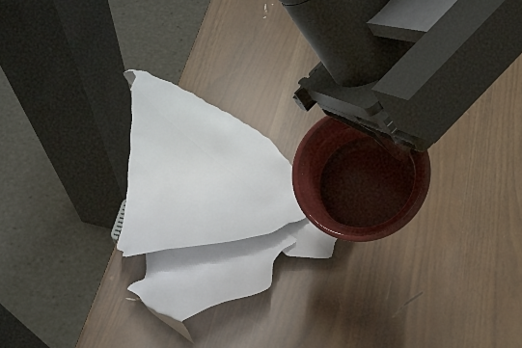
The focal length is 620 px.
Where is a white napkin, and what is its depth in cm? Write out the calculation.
Pixel: (220, 203)
Endpoints: (120, 232), (268, 138)
Apparent size = √((268 - 120)² + (232 - 138)²) = 175 px
Real size ≈ 16.7 cm
Depth = focal length · real size / apparent size = 620 · 16.7 / 175 = 59.2 cm
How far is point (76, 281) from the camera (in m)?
1.477
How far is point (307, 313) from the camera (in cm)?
55.8
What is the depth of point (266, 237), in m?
0.571
